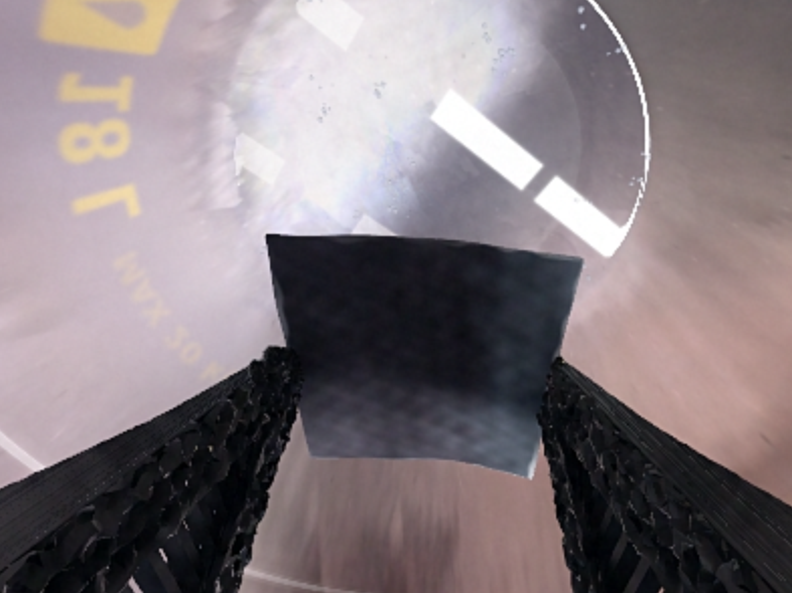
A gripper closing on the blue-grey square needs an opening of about 2.6 inches.
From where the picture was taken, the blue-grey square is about 3.4 inches away.
